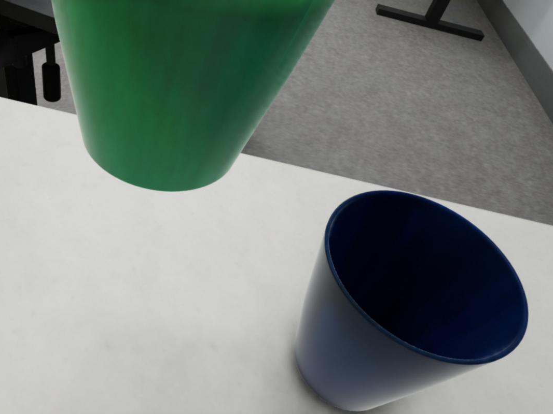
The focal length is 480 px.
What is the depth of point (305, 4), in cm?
10.1
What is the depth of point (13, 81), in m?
0.651
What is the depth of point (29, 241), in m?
0.251
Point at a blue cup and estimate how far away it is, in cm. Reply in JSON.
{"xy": [409, 327], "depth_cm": 23.6}
